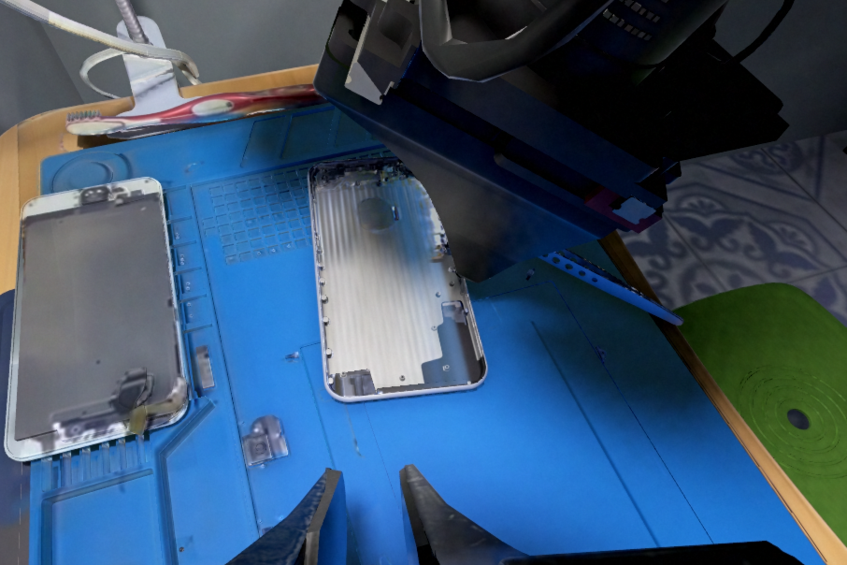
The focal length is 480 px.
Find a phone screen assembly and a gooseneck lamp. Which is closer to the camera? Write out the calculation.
Phone screen assembly: pixel (107, 283), depth: about 23.9 cm
Gooseneck lamp: pixel (137, 26), depth: about 31.1 cm
Compare the depths: 23.9 < 31.1
Answer: phone screen assembly
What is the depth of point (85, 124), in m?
0.287
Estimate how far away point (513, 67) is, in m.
0.075
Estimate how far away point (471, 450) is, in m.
0.215
